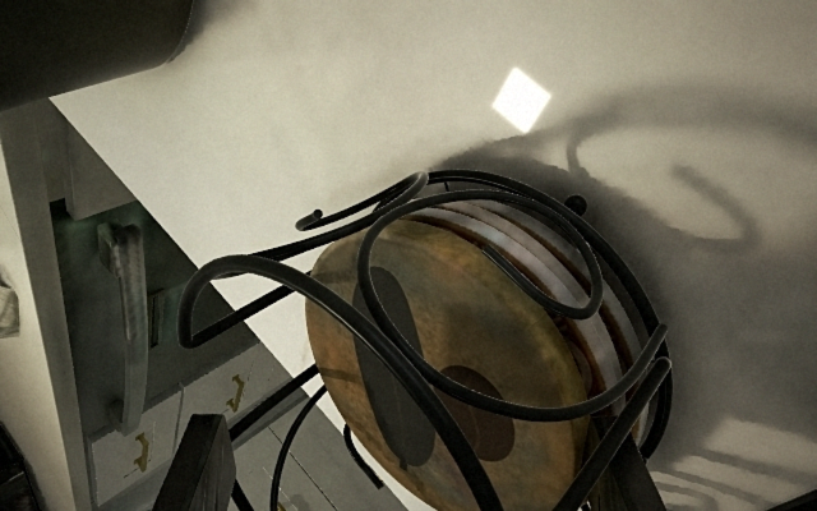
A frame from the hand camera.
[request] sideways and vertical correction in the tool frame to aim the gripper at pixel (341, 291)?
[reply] left: 20 mm / up: 13 mm
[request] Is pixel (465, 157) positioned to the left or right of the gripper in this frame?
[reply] right
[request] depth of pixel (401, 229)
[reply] about 150 mm
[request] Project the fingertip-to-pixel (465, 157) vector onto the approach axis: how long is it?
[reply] about 52 mm
